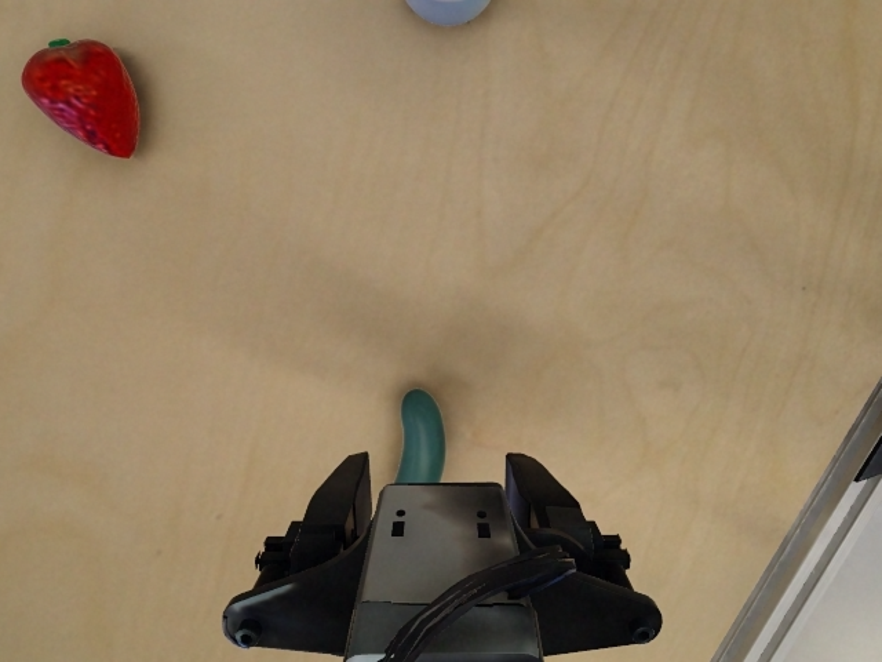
camera depth of the teal cucumber = 24.8 cm.
fingertip-to-red strawberry displacement = 14.1 cm left, 13.3 cm up and 6.8 cm forward.
finger-to-surface at x=688, y=498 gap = 16.6 cm.
alignment offset from the gripper axis to the surface at x=454, y=22 = 0.6 cm right and 17.5 cm up.
sideways move to the teal cucumber = 0.9 cm left.
fingertip-to-surface at x=619, y=414 lateral offset = 9.3 cm right.
